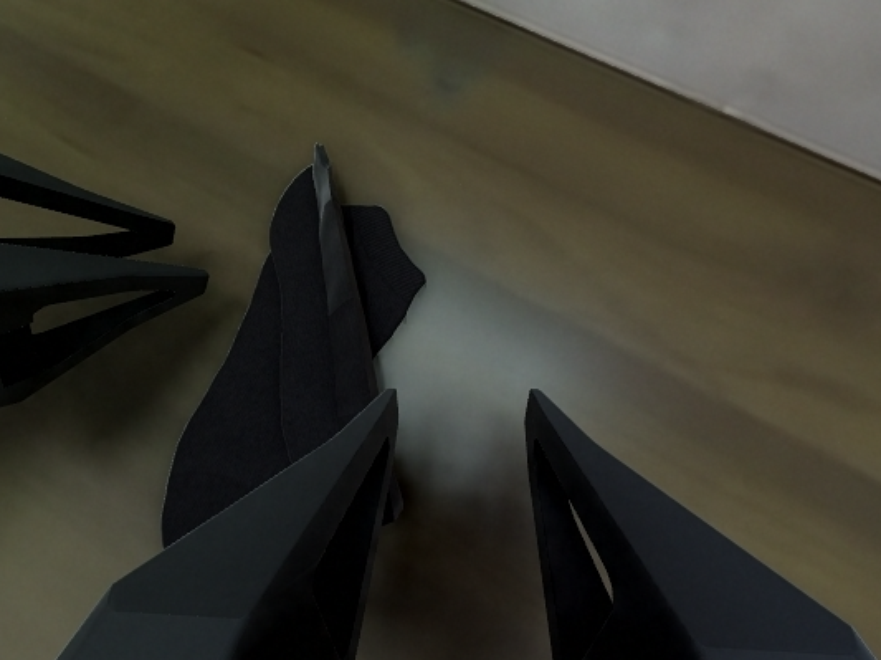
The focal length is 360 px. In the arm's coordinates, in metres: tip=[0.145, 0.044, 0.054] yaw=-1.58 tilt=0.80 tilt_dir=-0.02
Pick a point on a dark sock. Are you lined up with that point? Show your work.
Dark sock: at (324, 387)
Spot straight below the gripper: (457, 408)
Error right in the image ≈ -0.067 m
Error up in the image ≈ 0.007 m
Image right, in the arm's axes = (cos(yaw), sin(yaw)) = (cos(-1.58), sin(-1.58)) = (-0.009, -1.000)
Image up, in the arm's axes = (-sin(yaw), cos(yaw)) = (1.000, -0.009)
Move = error right × image right + error up × image up = -0.067 × (-0.009, -1.000) + 0.007 × (1.000, -0.009) = (0.008, 0.067) m
New position = tip + move = (0.145, 0.044) + (0.008, 0.067) = (0.153, 0.111) m
Length of the move = √(0.008² + 0.067²) = 0.067 m
Lined up (within 0.02 m)? 0.067 ≥ 0.02, so no
